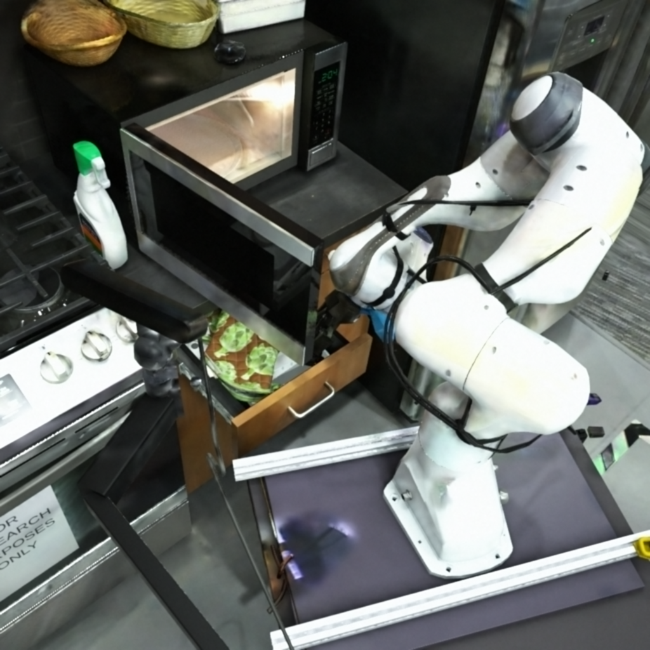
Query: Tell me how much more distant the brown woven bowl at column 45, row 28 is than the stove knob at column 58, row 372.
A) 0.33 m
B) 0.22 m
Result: B)
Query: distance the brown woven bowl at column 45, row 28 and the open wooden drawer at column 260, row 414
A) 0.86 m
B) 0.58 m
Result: A)
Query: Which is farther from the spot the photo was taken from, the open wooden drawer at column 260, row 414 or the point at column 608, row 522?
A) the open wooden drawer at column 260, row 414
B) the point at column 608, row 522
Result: A)
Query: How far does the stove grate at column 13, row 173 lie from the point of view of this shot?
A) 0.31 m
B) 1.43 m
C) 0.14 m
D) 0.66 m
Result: B)
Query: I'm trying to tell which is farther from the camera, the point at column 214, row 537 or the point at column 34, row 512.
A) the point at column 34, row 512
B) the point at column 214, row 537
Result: B)
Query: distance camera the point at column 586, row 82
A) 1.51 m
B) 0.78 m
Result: A)
